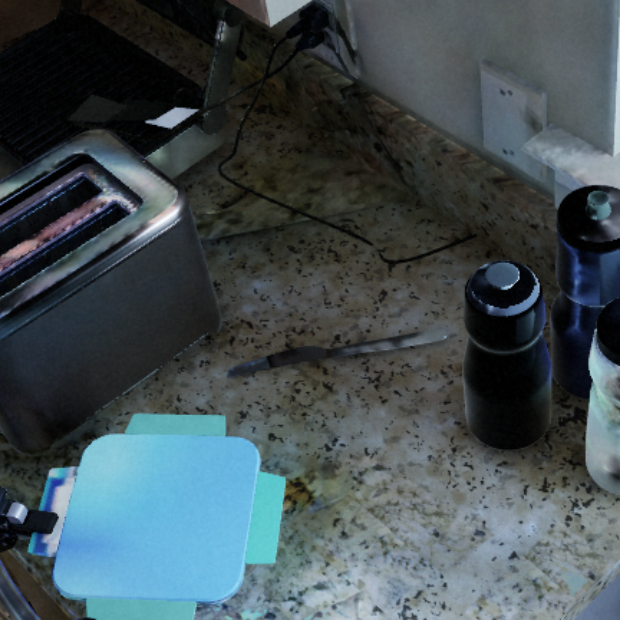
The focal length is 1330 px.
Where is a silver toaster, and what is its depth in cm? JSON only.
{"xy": [89, 273], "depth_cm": 127.1}
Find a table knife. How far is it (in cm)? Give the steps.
Position in the image: (236, 370)
Edge pixels: (231, 368), (444, 330)
Apparent size = sqrt((444 - 231)^2 + (368 - 330)^2) = 216 px
Real size ≈ 23.3 cm
Distance from the camera = focal length * real size / apparent size = 1330 * 23.3 / 216 = 143.5 cm
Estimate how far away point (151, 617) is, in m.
1.16
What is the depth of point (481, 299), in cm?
118.4
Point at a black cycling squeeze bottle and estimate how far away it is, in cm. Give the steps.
Position in the image: (515, 401)
Edge pixels: (462, 362), (550, 362)
Apparent size = 550 - 462 = 88 px
Real size ≈ 8.4 cm
Distance from the camera = focal length * real size / apparent size = 1330 * 8.4 / 88 = 127.0 cm
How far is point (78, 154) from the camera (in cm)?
138.0
